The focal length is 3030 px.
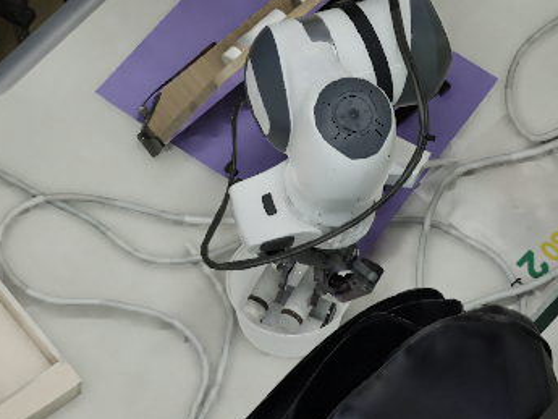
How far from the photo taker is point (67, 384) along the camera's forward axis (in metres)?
2.876

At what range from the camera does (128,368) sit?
2.917 meters

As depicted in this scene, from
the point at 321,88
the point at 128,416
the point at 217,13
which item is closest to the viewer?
the point at 321,88

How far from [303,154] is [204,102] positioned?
0.280 meters

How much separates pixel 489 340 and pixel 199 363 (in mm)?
539

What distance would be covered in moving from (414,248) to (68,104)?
38.3 centimetres

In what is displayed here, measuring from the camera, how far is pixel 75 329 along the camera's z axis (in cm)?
293.7

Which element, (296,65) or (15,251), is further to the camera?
(15,251)

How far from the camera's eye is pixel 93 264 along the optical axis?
297.2cm

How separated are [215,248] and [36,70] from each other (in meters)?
0.276

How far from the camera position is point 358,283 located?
2.793 metres

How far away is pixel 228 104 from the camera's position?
120.53 inches

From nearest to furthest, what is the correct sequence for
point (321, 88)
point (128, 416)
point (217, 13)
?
point (321, 88)
point (128, 416)
point (217, 13)

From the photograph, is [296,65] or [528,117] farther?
[528,117]

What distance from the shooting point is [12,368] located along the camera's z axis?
2.913 m

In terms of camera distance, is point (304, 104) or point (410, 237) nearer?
point (304, 104)

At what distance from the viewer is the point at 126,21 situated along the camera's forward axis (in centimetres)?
311.1

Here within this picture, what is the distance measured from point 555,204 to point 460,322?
0.588m

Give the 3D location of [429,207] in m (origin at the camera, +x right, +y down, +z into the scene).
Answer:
(0.148, -0.002, 2.979)

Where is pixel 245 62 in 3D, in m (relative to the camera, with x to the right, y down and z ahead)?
(-0.031, -0.136, 2.794)

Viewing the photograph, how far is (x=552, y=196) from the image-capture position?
9.875 ft

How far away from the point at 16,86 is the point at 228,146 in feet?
0.744

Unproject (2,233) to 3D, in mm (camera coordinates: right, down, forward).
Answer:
(-271, 24, 2967)
